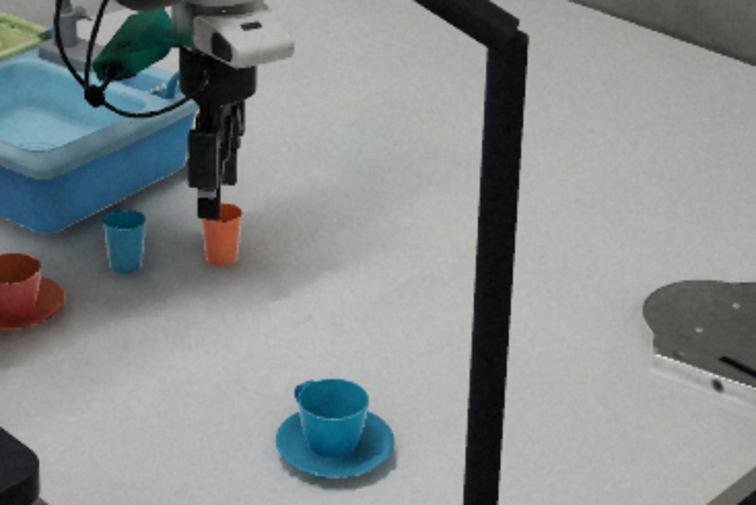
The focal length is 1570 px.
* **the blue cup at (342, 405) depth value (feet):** 4.3
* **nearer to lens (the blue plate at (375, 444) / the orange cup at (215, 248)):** blue plate
